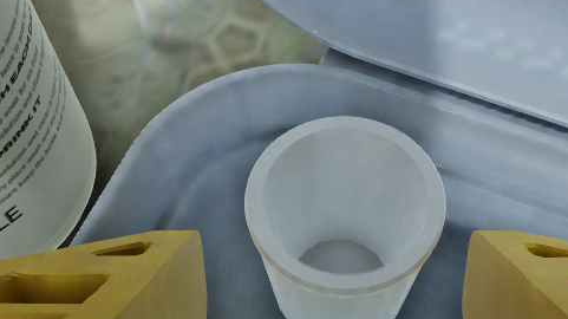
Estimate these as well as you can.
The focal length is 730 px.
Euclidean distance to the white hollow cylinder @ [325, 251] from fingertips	0.8 inches
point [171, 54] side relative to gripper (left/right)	Left
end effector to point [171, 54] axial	2.4 inches
